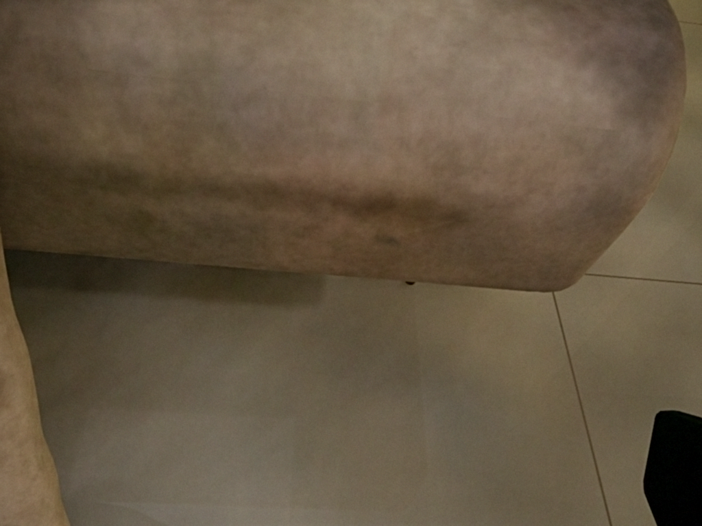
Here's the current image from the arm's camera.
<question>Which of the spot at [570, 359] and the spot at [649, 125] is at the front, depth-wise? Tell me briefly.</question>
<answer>It's the spot at [649, 125].</answer>
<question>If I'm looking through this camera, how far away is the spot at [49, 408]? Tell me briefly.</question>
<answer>524 millimeters, roughly.</answer>
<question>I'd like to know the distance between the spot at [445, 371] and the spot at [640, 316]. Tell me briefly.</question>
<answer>Best guess: 247 millimeters.</answer>
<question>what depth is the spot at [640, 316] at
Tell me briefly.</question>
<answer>That's 680 millimeters.</answer>
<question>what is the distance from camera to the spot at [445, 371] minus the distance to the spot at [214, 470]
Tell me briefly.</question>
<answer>Around 89 millimeters, I think.</answer>
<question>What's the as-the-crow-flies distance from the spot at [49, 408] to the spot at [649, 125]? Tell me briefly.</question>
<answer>They're about 503 millimeters apart.</answer>
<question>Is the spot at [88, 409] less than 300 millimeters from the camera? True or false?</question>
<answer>False</answer>
